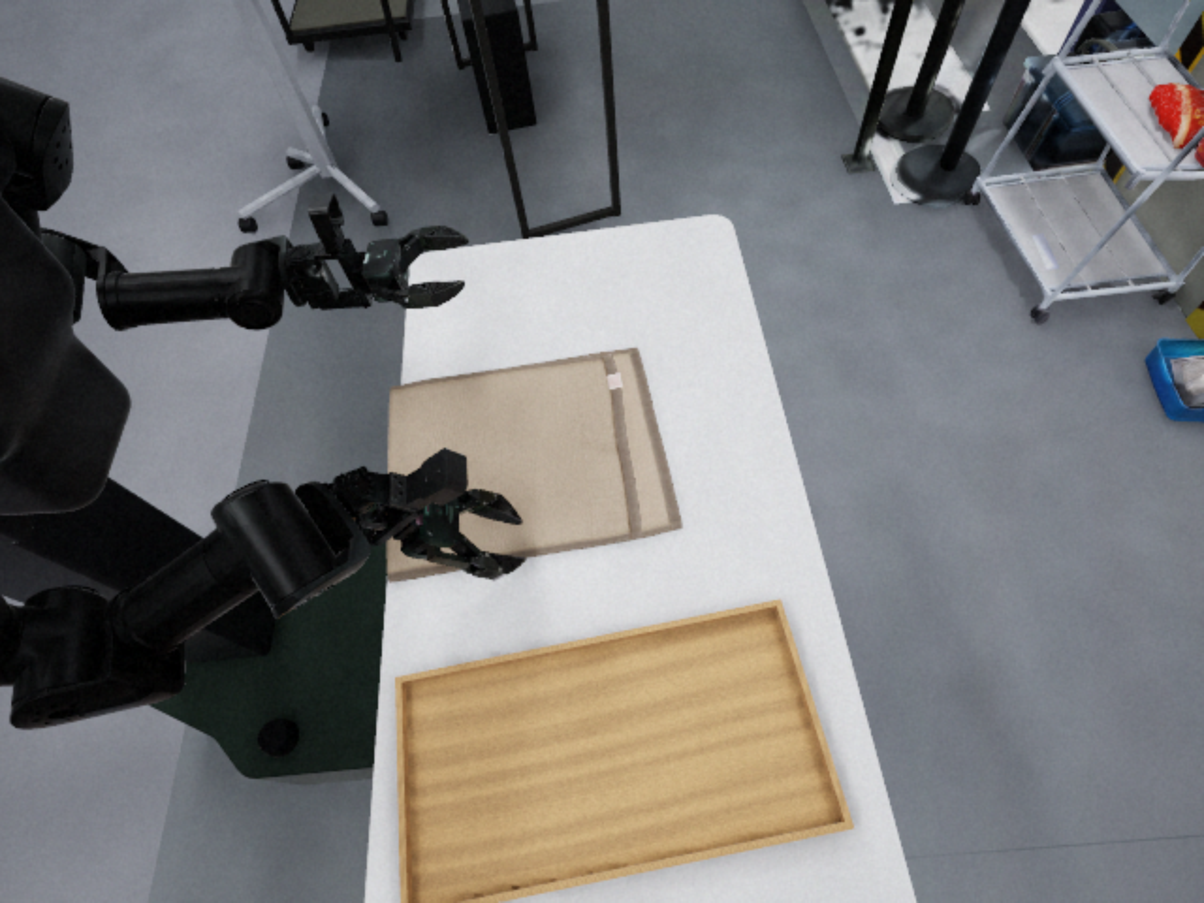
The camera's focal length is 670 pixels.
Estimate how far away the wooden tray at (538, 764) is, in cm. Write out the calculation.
Actual size ≈ 48.3 cm
Edges: (410, 797), (808, 716)
Apparent size = √((808 - 410)² + (797 - 716)²) = 406 px
Depth = focal length × actual size / apparent size = 670 × 48.3 / 406 = 79.7 cm
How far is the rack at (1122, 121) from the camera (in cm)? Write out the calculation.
Actual size ≈ 58.3 cm
Edges: (989, 162), (1198, 162)
Apparent size = 1198 - 989 = 209 px
Depth = focal length × actual size / apparent size = 670 × 58.3 / 209 = 186.9 cm
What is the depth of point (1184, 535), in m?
1.696
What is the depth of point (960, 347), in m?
2.032
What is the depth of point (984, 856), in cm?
139.0
